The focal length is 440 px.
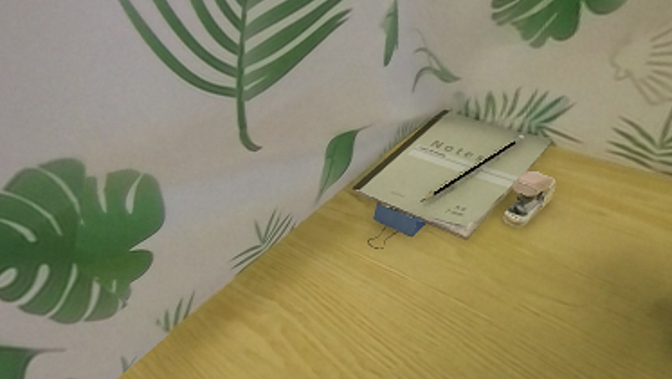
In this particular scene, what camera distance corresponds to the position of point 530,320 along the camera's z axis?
0.41 meters

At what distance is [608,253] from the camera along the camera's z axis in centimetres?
46.6

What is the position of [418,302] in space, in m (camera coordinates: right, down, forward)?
(0.078, 0.111, 0.430)

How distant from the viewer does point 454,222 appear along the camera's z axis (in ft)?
1.63

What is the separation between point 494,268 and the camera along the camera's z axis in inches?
18.08

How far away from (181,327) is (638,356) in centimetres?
39.9

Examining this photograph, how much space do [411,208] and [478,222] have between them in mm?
73

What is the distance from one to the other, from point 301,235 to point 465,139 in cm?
27.0

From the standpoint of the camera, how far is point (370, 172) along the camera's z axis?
1.948 feet

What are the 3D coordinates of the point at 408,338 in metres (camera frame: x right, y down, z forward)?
(0.063, 0.136, 0.399)

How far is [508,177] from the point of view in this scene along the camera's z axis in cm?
56.2

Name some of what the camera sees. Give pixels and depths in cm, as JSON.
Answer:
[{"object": "blue binder clip", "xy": [397, 219], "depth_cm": 50.6}, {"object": "pale grey-green notebook", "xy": [424, 148], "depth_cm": 62.6}, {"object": "pink mini stapler", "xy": [532, 194], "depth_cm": 48.4}]

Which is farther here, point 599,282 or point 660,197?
point 660,197

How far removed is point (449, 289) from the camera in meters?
0.44

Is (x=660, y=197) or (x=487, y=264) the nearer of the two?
(x=487, y=264)

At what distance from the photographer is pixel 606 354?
37.9 cm

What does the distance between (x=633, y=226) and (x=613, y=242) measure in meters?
0.04

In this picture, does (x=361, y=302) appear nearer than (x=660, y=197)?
Yes
